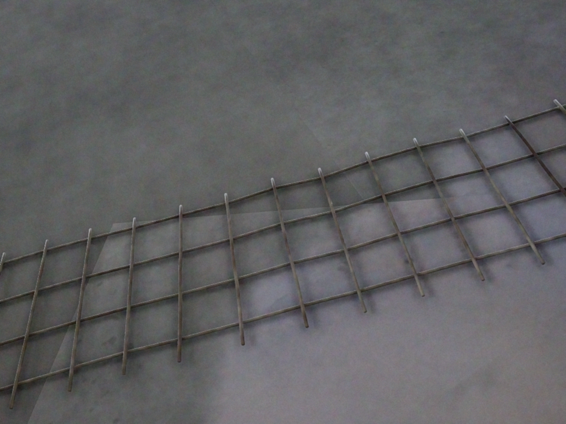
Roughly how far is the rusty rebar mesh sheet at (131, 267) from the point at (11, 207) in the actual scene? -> About 24.2 cm.
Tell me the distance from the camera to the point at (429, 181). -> About 65.1 cm.
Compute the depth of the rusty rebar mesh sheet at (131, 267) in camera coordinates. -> About 65.7 cm.
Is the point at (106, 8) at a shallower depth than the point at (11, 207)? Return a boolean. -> False
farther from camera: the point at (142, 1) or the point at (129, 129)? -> The point at (142, 1).
